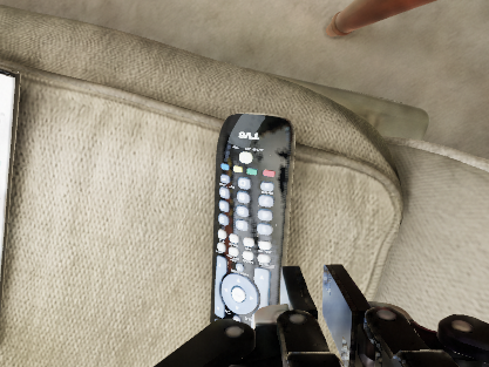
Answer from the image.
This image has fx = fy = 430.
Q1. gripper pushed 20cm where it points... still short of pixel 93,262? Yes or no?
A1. No.

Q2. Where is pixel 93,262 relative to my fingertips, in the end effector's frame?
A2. Move 12.0cm left, 3.7cm down and 11.5cm forward.

